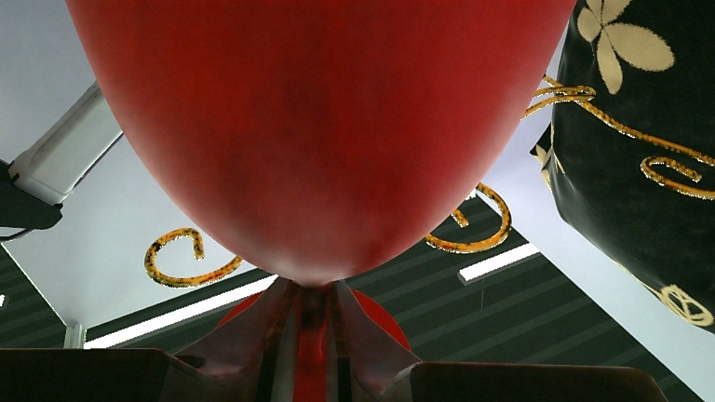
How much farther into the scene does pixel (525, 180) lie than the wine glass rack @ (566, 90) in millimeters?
736 mm.
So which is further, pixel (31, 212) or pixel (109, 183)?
Pixel (109, 183).
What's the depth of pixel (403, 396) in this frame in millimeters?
37 mm.
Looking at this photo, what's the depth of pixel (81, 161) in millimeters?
559 mm.
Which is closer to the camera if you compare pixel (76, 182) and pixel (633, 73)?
Pixel (633, 73).
